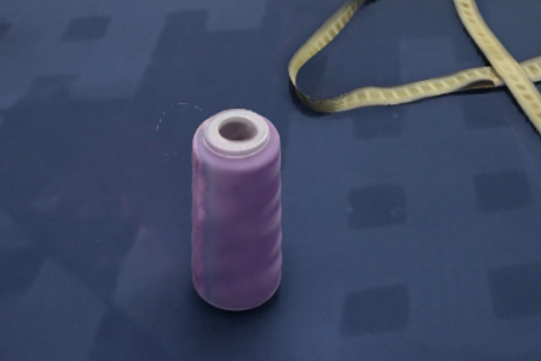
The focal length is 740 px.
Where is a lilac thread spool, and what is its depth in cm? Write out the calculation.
Location: (229, 245)
Endpoints: (192, 209), (280, 209)
Size in the image = 280 - 192 = 88 px
Actual size ≈ 4.2 cm
Depth = focal length · actual size / size in the image = 740 · 4.2 / 88 = 35.3 cm
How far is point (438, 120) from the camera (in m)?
0.51
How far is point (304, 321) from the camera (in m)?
0.38
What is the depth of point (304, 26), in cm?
60.0
